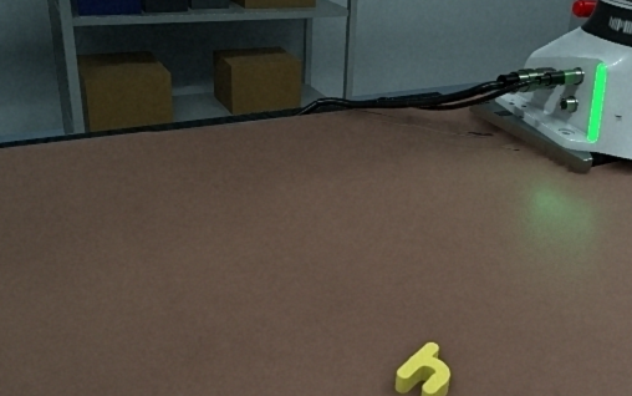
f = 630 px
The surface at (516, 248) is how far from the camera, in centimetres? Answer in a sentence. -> Measured from the camera, the surface at (516, 248) is 45.2 centimetres away.
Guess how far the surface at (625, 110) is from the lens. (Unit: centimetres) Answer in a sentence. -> In this image, the depth of the surface at (625, 110) is roughly 55.8 centimetres.
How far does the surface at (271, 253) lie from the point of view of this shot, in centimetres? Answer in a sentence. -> The picture puts the surface at (271, 253) at a depth of 44.4 centimetres.
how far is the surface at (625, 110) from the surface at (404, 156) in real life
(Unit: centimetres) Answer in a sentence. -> Measured in 3D, the distance from the surface at (404, 156) to the surface at (625, 110) is 21.5 centimetres.
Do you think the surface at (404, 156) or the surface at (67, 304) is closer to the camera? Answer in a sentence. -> Looking at the surface at (404, 156) and the surface at (67, 304), the camera sits closer to the surface at (67, 304).
